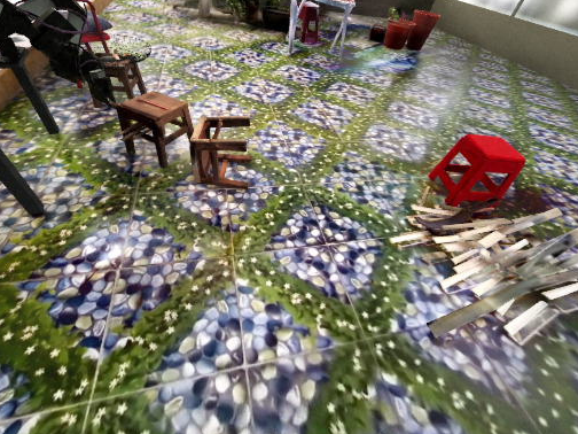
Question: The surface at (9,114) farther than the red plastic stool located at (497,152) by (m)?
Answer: 0.23

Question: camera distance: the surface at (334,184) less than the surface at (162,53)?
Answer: Yep.

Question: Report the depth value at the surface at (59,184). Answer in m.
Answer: 1.16

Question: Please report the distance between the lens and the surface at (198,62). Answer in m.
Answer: 2.39

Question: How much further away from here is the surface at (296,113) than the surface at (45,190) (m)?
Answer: 0.81

